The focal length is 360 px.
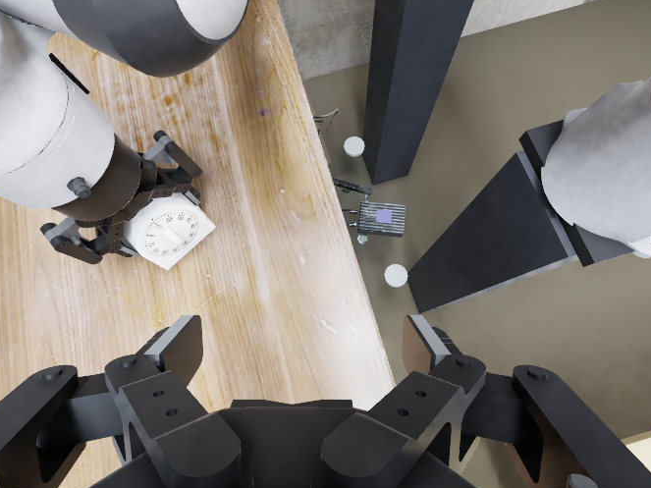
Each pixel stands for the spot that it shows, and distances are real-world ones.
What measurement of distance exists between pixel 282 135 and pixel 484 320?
1.044 metres

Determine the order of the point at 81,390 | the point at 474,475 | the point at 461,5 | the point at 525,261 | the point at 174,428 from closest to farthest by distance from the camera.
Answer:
the point at 174,428 < the point at 81,390 < the point at 525,261 < the point at 461,5 < the point at 474,475

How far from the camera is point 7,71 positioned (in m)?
0.173

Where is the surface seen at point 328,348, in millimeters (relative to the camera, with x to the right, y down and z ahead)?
(3, 115, 405)

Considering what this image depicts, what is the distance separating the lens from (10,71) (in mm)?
175

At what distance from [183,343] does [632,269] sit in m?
1.571

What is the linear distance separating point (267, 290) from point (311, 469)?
36.0cm

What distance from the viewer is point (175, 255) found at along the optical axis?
42.5 centimetres

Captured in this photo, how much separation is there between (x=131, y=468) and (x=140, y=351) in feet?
0.203

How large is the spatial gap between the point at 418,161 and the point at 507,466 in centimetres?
105.1

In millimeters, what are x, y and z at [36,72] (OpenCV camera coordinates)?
(-156, -93, 193)

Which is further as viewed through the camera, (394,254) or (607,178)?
(394,254)

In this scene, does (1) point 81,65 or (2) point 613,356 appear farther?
(2) point 613,356

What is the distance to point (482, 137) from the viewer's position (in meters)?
1.415

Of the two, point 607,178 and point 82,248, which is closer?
point 82,248

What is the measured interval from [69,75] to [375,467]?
34.1 cm

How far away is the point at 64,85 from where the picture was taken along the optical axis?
209 mm

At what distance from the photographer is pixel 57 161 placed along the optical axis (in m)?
0.213

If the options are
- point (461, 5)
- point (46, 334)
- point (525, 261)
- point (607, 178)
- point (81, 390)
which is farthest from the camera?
point (461, 5)

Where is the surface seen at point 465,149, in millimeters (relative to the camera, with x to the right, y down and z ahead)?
(537, -363, 1406)

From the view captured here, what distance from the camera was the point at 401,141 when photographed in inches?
44.09

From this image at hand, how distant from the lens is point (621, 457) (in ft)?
0.244

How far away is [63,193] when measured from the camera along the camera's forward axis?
23.3 centimetres
